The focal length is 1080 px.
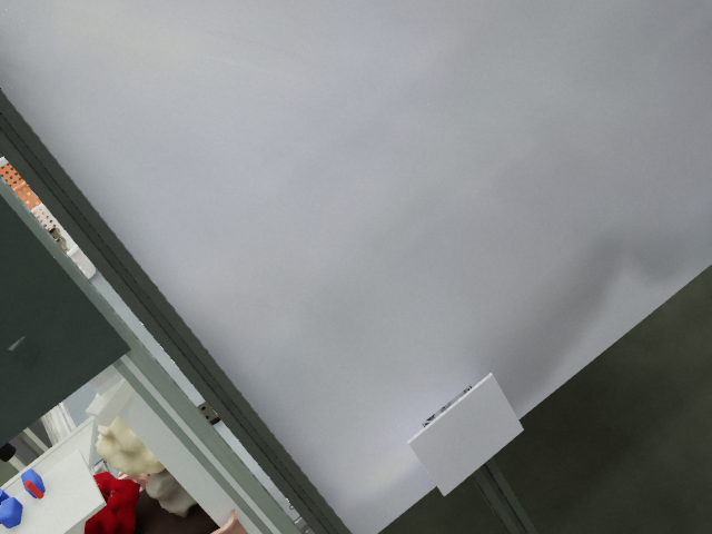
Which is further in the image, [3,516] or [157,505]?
[157,505]

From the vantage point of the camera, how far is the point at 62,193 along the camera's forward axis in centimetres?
116.3

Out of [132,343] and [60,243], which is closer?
[132,343]

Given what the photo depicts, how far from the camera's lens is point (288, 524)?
1460 millimetres

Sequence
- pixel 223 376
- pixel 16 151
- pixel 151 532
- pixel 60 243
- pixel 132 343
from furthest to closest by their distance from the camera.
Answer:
1. pixel 60 243
2. pixel 151 532
3. pixel 223 376
4. pixel 132 343
5. pixel 16 151

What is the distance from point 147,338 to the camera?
206.4cm

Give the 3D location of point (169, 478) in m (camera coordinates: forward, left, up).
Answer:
(1.426, 0.247, -0.281)

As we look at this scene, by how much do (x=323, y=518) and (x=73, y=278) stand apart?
0.557 metres

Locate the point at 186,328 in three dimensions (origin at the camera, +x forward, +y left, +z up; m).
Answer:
(1.286, 0.203, -0.074)

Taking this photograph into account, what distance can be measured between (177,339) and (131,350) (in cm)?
7.3

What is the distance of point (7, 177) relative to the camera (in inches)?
104.69

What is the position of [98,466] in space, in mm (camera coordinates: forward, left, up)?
(1856, 444, -344)

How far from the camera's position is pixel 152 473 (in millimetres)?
1446

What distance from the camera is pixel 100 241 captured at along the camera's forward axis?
1.205 m

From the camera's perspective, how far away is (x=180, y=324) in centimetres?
128.0

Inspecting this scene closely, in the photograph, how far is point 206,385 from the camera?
52.39 inches

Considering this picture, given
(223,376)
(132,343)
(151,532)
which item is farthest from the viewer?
(151,532)

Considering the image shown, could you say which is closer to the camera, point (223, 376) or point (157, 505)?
point (223, 376)

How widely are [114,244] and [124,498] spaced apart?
43.1cm

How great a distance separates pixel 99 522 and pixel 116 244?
435mm

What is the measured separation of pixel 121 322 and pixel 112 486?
35.0 centimetres

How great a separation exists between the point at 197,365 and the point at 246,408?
93 mm

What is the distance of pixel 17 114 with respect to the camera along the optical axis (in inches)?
43.13
